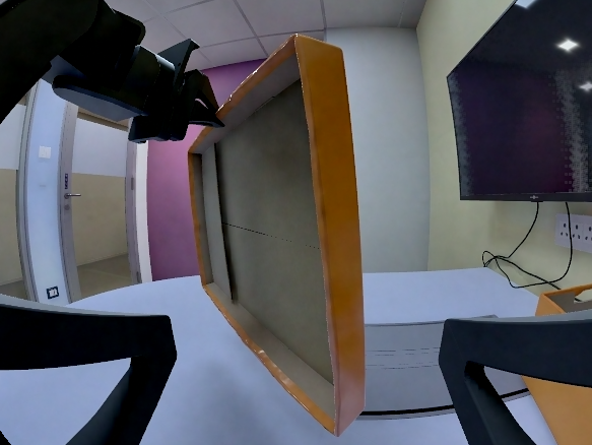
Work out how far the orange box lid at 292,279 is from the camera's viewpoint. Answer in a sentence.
As far as I can tell, the orange box lid at 292,279 is 22.9cm from the camera.
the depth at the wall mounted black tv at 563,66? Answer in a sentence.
The wall mounted black tv at 563,66 sits 28.7cm from the camera.
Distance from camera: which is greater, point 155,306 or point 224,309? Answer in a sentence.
Of point 155,306 and point 224,309, the camera is farther from point 155,306.
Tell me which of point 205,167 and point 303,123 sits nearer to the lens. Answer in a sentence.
When point 205,167 and point 303,123 are compared by distance to the camera, the closer is point 303,123.
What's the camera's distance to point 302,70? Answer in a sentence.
The estimated depth of point 302,70 from the camera is 12.0cm.
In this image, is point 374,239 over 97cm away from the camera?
yes
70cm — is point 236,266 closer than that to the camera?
yes
